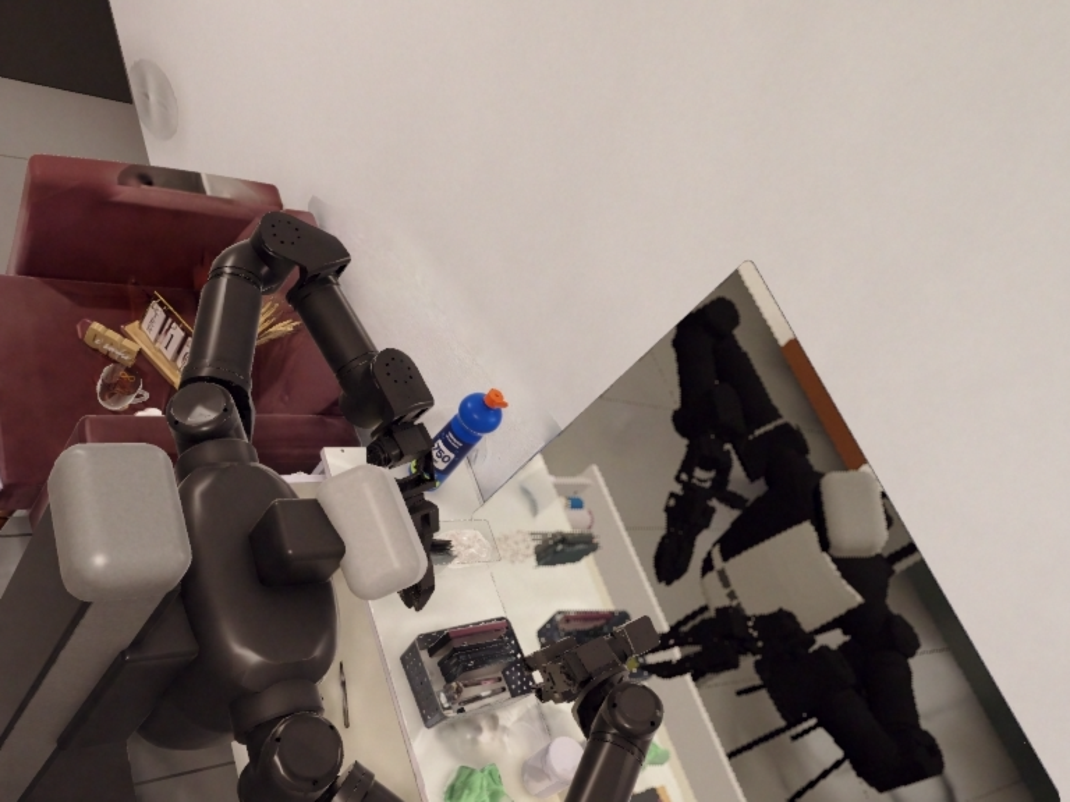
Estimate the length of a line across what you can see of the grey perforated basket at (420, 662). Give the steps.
Real span ≈ 20.7 cm
Edges: (409, 686), (523, 652)
Span in pixels = √((523 − 409)² + (686 − 652)²) = 119 px
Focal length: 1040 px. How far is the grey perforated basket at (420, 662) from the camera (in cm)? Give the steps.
Distance = focal length × real span ÷ span in pixels = 1040 × 20.7 ÷ 119 = 180.9 cm
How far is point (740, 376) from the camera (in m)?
1.52
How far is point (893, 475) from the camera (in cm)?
133.4
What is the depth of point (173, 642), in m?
1.15
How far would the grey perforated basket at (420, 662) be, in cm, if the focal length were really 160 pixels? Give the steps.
Distance = focal length × real span ÷ span in pixels = 160 × 20.7 ÷ 119 = 27.8 cm
